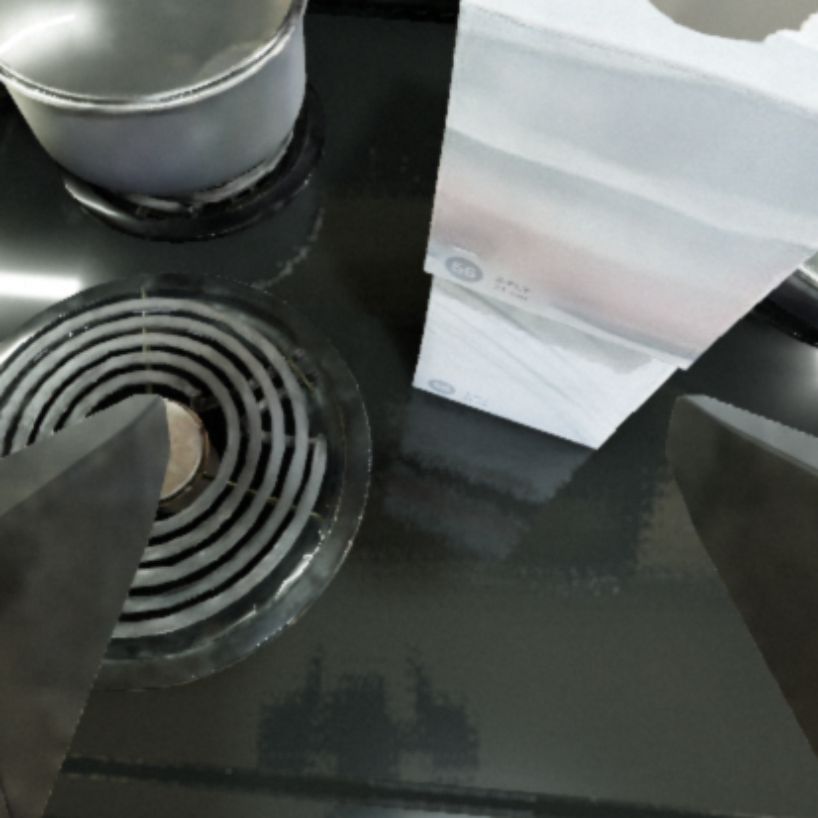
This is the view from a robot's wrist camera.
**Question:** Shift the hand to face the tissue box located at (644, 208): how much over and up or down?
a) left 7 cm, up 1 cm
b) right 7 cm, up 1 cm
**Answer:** b)

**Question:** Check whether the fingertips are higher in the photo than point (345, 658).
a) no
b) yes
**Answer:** b)

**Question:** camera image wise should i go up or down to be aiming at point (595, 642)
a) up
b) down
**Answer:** b)

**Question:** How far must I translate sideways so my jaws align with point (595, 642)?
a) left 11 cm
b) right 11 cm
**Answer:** b)

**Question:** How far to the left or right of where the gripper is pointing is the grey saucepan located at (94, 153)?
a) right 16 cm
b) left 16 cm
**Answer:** b)

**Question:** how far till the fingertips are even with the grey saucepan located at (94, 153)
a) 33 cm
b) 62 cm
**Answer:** a)

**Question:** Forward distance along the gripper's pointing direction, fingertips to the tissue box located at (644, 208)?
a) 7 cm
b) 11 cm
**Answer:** b)

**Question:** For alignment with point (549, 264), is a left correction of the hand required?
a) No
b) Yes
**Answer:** a)

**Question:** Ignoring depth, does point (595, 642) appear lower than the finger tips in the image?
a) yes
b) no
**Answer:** a)

